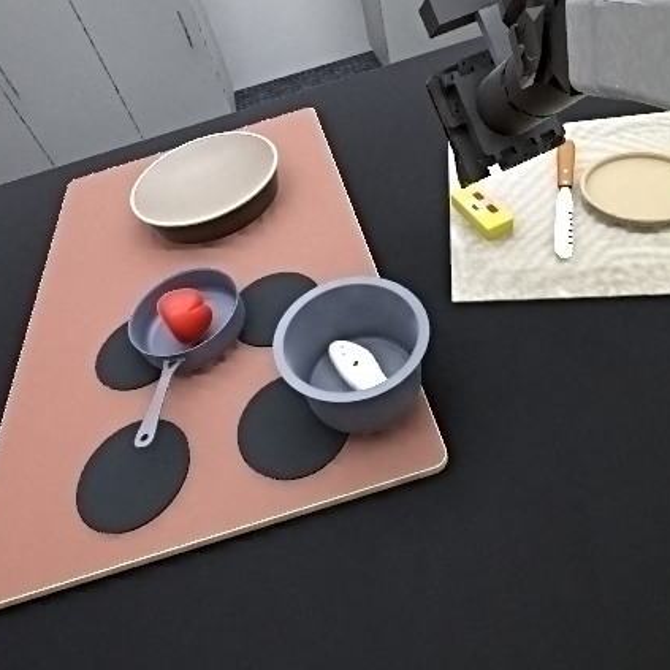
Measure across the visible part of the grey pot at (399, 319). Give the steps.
Actual size ≈ 13.4 cm
Opposite edges: (307, 291), (412, 407)
Size in pixels = √((412 - 307)² + (407 - 291)²) = 156 px
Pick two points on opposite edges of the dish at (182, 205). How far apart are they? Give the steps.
Actual size ≈ 19.0 cm
Opposite edges: (139, 216), (277, 161)
Size in pixels = √((277 - 139)² + (216 - 161)²) = 149 px
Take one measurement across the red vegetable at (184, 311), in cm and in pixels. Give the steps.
Actual size ≈ 5.5 cm
Opposite edges: (171, 291), (202, 337)
Size in pixels = √((202 - 171)² + (337 - 291)²) = 55 px
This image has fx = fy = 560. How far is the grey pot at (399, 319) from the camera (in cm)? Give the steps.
Depth = focal length × actual size / size in pixels = 560 × 13.4 / 156 = 48.1 cm
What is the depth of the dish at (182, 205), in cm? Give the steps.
Depth = focal length × actual size / size in pixels = 560 × 19.0 / 149 = 71.4 cm
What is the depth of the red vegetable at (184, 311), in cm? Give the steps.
Depth = focal length × actual size / size in pixels = 560 × 5.5 / 55 = 56.0 cm
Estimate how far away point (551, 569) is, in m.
0.382
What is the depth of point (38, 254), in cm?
79.6
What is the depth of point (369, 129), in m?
0.841
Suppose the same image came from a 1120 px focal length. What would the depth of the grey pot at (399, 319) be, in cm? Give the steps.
Depth = focal length × actual size / size in pixels = 1120 × 13.4 / 156 = 96.2 cm
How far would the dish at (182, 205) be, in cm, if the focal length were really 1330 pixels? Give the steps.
Depth = focal length × actual size / size in pixels = 1330 × 19.0 / 149 = 169.6 cm
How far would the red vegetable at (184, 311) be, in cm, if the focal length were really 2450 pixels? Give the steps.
Depth = focal length × actual size / size in pixels = 2450 × 5.5 / 55 = 245.0 cm
